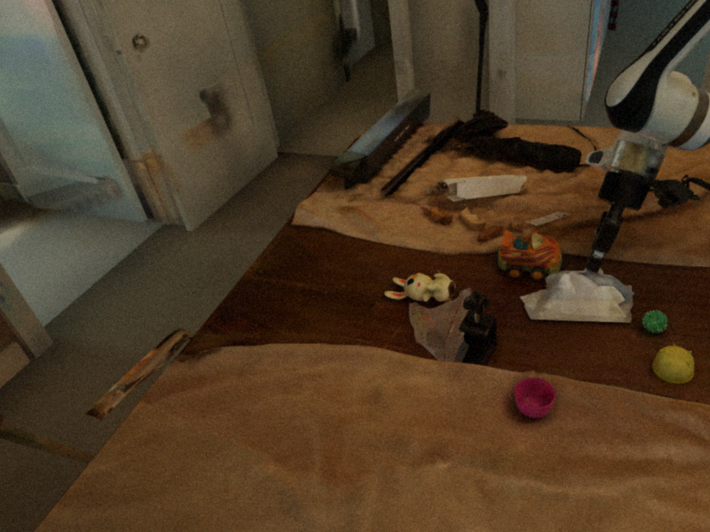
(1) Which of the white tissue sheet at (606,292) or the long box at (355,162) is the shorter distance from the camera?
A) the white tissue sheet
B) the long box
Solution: A
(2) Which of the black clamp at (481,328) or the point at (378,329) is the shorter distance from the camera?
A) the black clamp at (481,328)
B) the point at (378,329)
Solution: A
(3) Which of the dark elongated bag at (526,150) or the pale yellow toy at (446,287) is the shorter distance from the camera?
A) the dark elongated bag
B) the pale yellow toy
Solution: B
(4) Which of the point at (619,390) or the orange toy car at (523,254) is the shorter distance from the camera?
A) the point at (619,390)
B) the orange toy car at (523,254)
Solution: A
